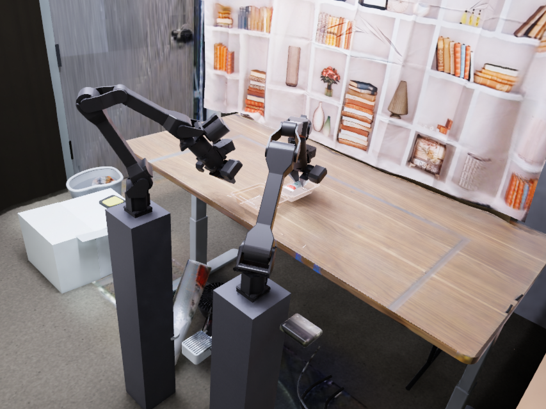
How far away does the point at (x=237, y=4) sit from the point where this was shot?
211 centimetres
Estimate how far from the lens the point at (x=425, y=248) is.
142 centimetres
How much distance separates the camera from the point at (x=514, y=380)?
210 centimetres
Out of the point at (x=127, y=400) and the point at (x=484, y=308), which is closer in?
the point at (x=484, y=308)
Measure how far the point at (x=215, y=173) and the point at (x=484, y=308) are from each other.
86 centimetres
